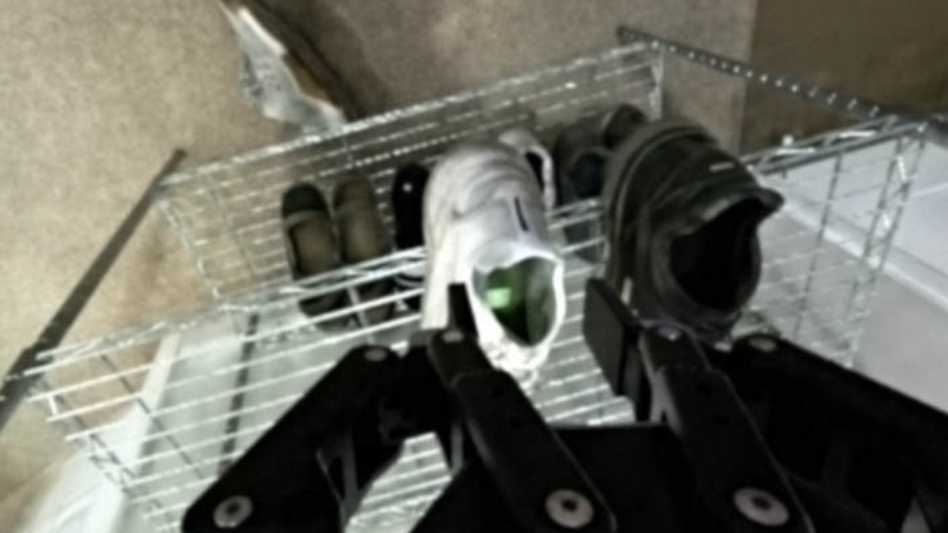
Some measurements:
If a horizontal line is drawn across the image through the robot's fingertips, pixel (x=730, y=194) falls above it.
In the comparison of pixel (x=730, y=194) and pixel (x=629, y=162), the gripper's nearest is pixel (x=730, y=194).
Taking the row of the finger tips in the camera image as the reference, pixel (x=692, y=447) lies below it.
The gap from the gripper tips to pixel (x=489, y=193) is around 0.20 m.
